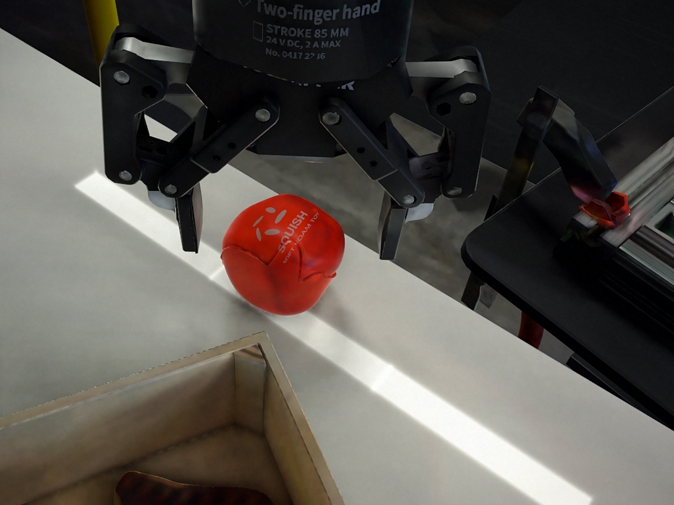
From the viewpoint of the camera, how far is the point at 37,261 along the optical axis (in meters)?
0.36

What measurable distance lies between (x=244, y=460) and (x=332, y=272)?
0.10 m

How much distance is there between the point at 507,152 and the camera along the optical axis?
1.81 m

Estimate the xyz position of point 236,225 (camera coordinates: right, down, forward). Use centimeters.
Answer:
(-4.8, -1.3, 33.0)

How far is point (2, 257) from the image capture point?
0.36m

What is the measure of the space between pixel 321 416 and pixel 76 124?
25.2 cm

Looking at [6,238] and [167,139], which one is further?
[167,139]

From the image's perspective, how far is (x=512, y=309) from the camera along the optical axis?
146.6 centimetres

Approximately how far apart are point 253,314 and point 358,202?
1.30m

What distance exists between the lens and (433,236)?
1.58 metres

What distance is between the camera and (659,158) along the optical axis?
21.76 inches

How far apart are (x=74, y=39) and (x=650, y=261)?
1.90 metres

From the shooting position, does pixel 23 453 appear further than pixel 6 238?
No

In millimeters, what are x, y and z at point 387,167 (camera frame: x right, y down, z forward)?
(20, -34, 272)

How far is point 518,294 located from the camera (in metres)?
0.50

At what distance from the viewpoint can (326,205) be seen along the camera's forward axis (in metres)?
1.62

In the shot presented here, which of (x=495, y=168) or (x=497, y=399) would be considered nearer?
(x=497, y=399)
